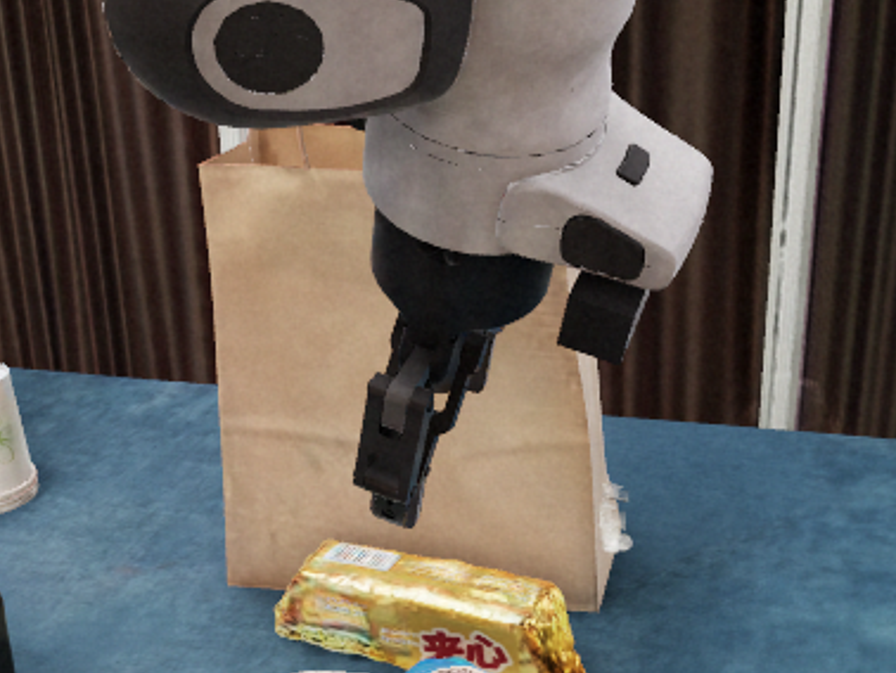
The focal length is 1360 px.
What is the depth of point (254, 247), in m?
0.748
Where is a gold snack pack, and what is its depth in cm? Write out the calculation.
Location: (522, 638)
Edge pixels: (289, 583), (573, 646)
Size in pixels = √((573 − 289)² + (646 − 583)²) = 291 px
Physical size ≈ 15.9 cm
Depth = focal length × physical size / size in pixels = 1360 × 15.9 / 291 = 74.3 cm
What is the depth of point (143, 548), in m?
0.873
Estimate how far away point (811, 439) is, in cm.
100.2
